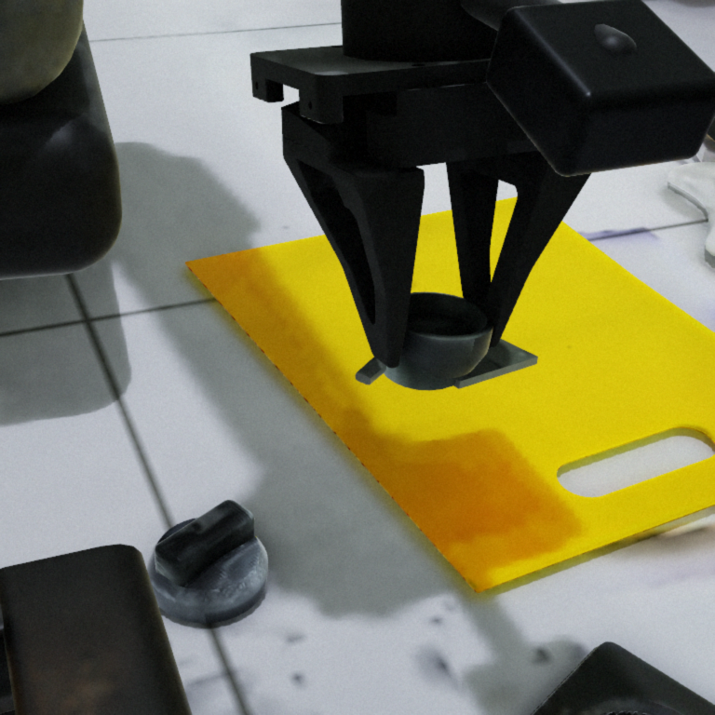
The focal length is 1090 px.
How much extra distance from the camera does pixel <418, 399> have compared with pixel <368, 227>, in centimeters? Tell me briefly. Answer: Depth difference is 15 centimetres.
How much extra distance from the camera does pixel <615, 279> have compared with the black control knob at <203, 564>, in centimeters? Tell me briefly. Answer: Depth difference is 20 centimetres.
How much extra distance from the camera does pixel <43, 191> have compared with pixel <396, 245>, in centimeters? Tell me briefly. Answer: Depth difference is 8 centimetres.
